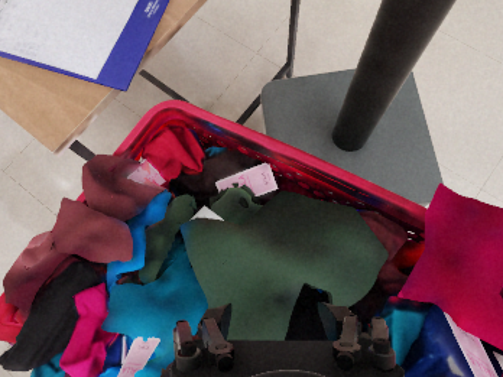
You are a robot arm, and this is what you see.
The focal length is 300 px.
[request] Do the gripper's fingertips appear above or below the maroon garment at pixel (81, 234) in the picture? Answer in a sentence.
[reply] The gripper's fingertips appear below the maroon garment at pixel (81, 234) in the picture.
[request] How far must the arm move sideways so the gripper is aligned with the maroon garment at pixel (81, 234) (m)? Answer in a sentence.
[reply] Relative to the jaws, the side-to-side position of the maroon garment at pixel (81, 234) is 0.256 meters to the left.
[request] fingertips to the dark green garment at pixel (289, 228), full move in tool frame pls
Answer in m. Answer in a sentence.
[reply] Move 0.022 meters to the right, 0.054 meters up and 0.115 meters forward.
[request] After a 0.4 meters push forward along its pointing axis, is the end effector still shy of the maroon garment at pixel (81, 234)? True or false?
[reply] False
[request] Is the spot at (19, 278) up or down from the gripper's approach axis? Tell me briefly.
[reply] Go down.
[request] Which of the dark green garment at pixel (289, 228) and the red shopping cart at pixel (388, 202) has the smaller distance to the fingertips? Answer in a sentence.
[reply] In the comparison of the dark green garment at pixel (289, 228) and the red shopping cart at pixel (388, 202), the gripper's nearest is the dark green garment.
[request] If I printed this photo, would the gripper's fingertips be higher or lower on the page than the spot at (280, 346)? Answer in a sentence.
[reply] In the photo, the gripper's fingertips appear higher than the spot at (280, 346).
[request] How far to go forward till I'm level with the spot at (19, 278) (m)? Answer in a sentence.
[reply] The forward offset of the spot at (19, 278) from the gripper's fingertips along the gripper's pointing direction is 0.160 meters.
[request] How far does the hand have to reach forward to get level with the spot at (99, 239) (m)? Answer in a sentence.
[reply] Depth-wise, along the approach, the spot at (99, 239) lies in front of the fingers by 0.166 meters.
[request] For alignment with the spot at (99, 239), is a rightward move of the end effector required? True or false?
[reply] False
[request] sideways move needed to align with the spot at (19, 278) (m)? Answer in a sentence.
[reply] The side-to-side move that centers the gripper on the spot at (19, 278) is 0.342 meters to the left.
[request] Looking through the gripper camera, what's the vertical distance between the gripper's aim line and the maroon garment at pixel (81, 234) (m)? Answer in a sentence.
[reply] Aligning the fingers with the maroon garment at pixel (81, 234), as seen in the wrist camera, takes a vertical move of 0.042 meters up.
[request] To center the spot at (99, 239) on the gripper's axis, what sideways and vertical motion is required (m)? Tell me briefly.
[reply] Shift 0.232 meters to the left and 0.036 meters up.
